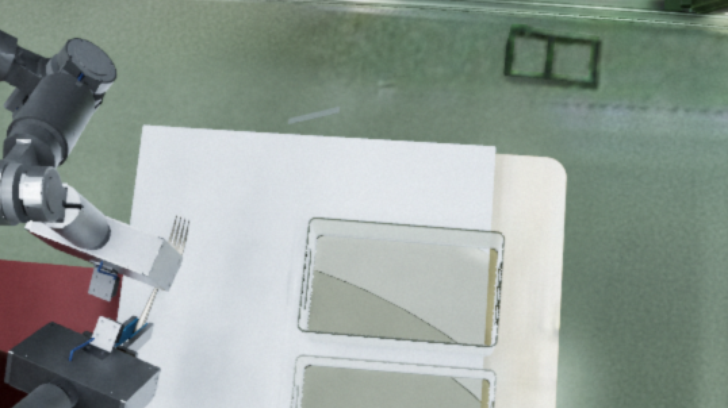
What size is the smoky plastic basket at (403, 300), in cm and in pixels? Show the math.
Real size ≈ 27.0 cm
Edge pixels: (302, 277), (500, 294)
Apparent size = sqrt((500 - 302)^2 + (294 - 277)^2) = 199 px
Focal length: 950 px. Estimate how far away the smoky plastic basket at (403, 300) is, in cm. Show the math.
Depth = focal length * real size / apparent size = 950 * 27.0 / 199 = 128.9 cm
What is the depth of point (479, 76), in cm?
204.4
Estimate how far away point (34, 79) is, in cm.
102.8
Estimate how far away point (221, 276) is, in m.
1.310
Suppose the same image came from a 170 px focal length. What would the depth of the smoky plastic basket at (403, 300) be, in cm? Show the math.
Depth = focal length * real size / apparent size = 170 * 27.0 / 199 = 23.1 cm
